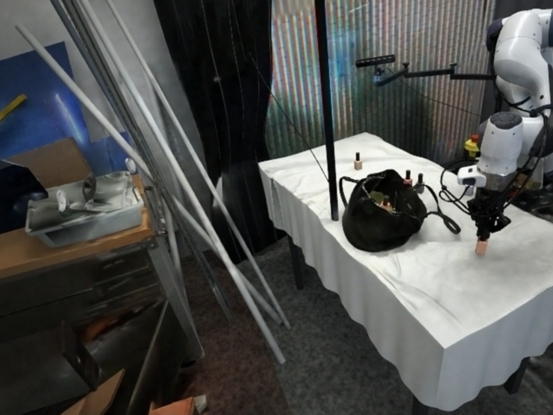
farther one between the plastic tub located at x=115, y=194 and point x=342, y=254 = The plastic tub located at x=115, y=194
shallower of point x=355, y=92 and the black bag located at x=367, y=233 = The black bag located at x=367, y=233
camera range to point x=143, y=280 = 145 cm
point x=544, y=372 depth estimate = 155 cm
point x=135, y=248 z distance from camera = 137 cm
